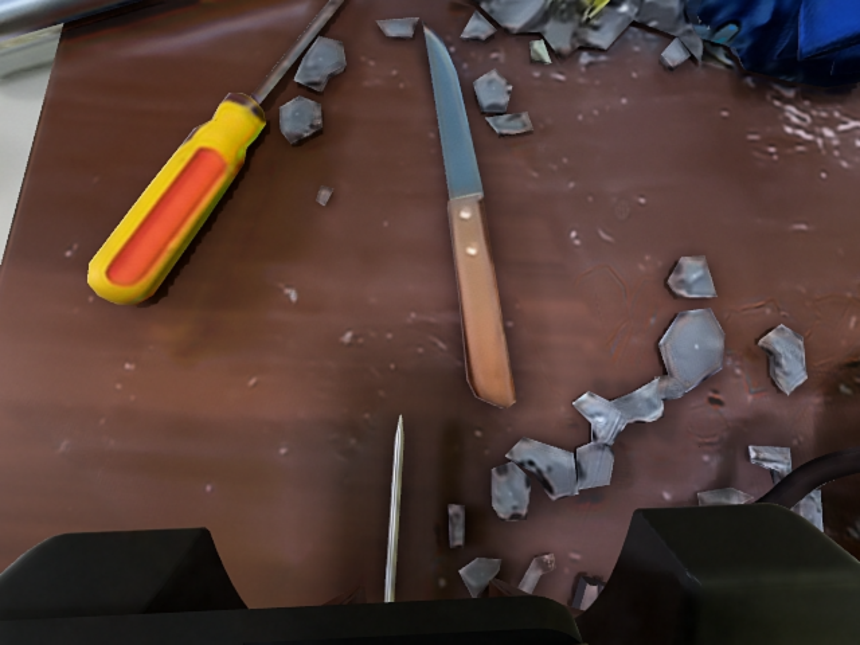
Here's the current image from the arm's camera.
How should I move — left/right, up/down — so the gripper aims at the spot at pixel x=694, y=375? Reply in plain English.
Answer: I'd say 134 mm to the right and 48 mm up.
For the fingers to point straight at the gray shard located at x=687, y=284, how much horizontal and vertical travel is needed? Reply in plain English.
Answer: You'd go 137 mm to the right and 90 mm up.
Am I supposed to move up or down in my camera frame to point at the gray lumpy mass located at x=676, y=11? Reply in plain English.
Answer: Up.
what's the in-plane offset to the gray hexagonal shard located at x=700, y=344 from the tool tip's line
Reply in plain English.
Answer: About 139 mm to the right and 62 mm up.
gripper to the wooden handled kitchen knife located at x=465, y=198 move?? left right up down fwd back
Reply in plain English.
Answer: It's 24 mm to the right, 133 mm up and 119 mm forward.
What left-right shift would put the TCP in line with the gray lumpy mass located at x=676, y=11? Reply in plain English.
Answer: Looks like 156 mm to the right.
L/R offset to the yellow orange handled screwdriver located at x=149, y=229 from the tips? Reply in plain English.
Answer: 134 mm to the left, more or less.
